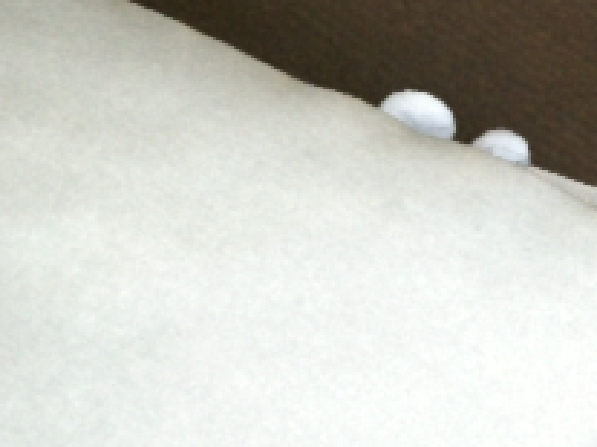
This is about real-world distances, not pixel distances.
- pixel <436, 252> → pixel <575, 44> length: 224 millimeters
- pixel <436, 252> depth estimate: 739 millimeters
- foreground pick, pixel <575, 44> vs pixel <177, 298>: pixel <177, 298>
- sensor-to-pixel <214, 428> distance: 692 millimeters
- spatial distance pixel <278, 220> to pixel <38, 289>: 56 millimeters
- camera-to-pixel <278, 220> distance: 727 millimeters
